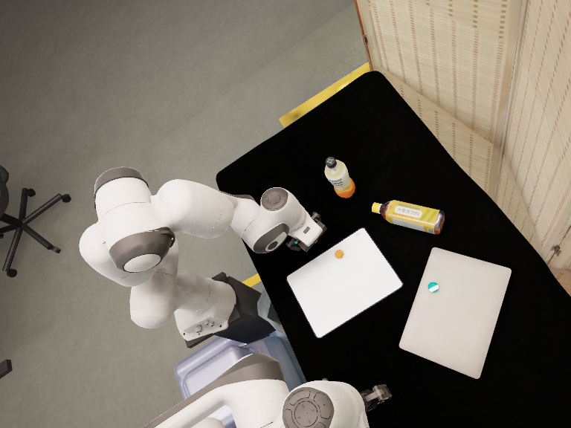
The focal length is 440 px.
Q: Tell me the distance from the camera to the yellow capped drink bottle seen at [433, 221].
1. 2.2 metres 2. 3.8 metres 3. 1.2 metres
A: 3. 1.2 metres
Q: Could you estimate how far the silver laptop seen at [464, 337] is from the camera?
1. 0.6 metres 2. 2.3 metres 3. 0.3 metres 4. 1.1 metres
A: 4. 1.1 metres
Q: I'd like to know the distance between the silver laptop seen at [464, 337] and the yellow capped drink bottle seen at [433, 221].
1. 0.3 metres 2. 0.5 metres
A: 1. 0.3 metres
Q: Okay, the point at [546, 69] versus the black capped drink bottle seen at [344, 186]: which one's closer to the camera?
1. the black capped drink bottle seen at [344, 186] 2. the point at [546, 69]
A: 2. the point at [546, 69]
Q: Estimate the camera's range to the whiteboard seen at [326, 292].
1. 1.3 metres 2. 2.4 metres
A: 1. 1.3 metres
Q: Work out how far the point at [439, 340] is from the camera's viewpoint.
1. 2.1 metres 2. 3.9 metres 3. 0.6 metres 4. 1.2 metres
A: 4. 1.2 metres
